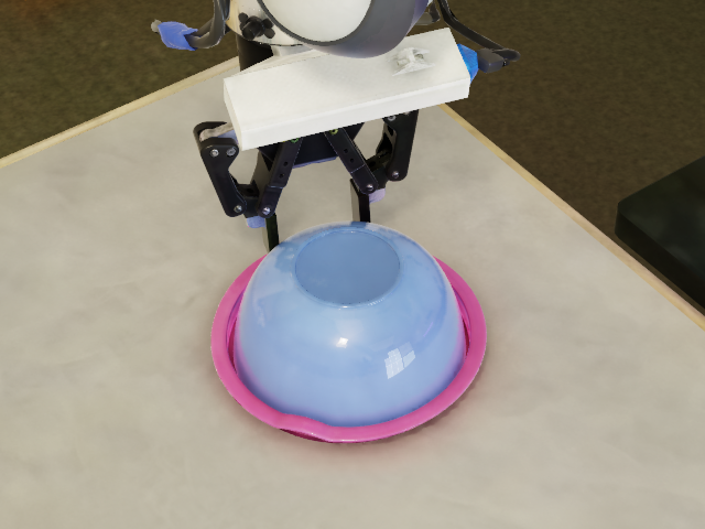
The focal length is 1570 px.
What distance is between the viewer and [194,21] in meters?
2.547

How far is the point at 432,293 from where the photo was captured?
3.142 feet

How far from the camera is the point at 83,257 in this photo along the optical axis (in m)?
1.078

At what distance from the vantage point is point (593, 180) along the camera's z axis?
2.259 meters

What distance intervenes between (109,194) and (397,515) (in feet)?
1.137

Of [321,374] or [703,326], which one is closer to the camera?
[321,374]

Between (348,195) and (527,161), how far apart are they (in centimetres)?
120.3

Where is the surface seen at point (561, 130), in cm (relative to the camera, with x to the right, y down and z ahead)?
(31.1, -19.9, 233.8)

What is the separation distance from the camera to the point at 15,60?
2481 millimetres

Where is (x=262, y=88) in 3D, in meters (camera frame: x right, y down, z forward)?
(-0.049, -0.096, 0.859)

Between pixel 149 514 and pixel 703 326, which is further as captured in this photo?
pixel 703 326

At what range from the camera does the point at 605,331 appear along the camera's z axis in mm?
1022

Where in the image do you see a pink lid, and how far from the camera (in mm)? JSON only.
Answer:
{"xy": [223, 339], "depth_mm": 1001}

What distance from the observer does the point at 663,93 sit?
2.398 meters

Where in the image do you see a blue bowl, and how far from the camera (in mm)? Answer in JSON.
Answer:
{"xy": [320, 298], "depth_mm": 942}

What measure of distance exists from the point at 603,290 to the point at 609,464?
0.147m

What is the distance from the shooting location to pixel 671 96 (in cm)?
239.2

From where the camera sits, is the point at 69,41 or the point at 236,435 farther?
the point at 69,41

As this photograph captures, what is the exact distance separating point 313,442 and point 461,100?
1.488 meters
